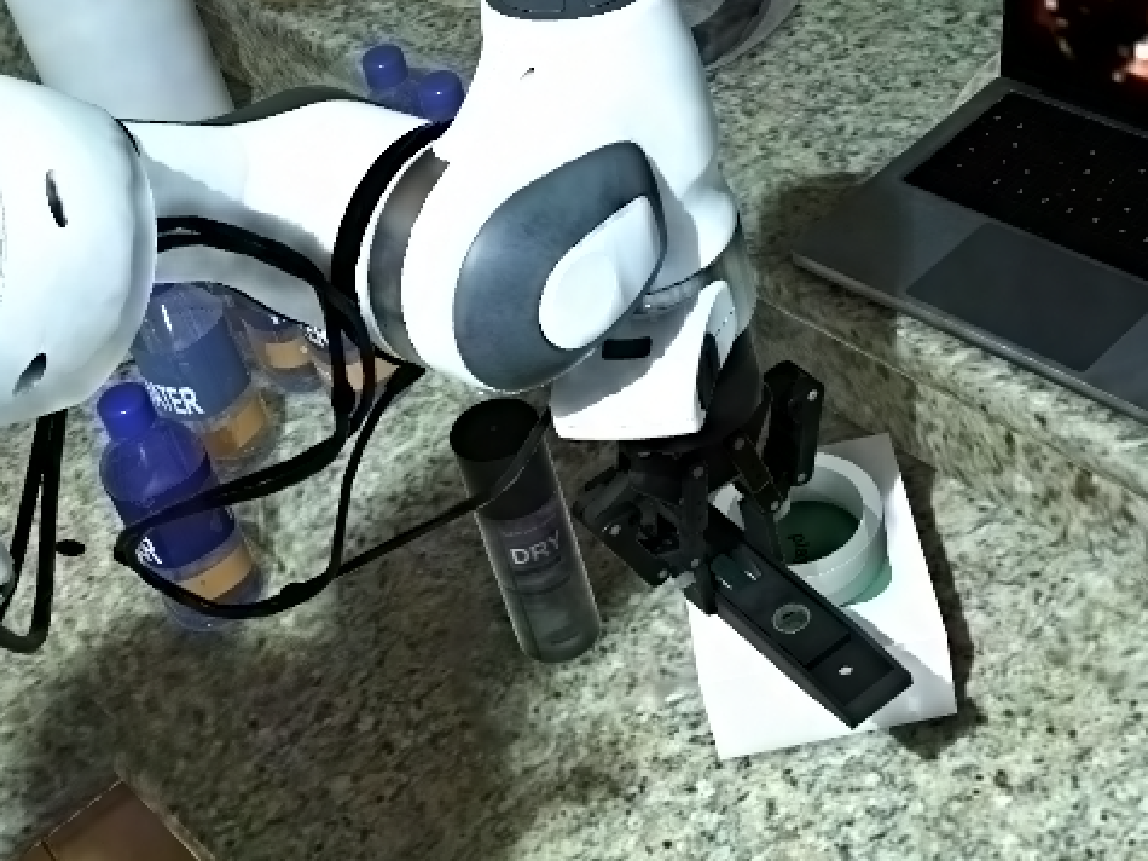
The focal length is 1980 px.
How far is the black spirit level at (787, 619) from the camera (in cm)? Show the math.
Physical size ≈ 4.2 cm
Opposite edges: (759, 652), (814, 588)
Apparent size = √((814 − 759)² + (652 − 588)²) = 84 px
Distance from the camera = focal length × physical size ÷ apparent size = 1980 × 4.2 ÷ 84 = 99.0 cm
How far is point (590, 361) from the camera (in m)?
0.834
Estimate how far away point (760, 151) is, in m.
1.340
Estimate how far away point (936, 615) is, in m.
1.070
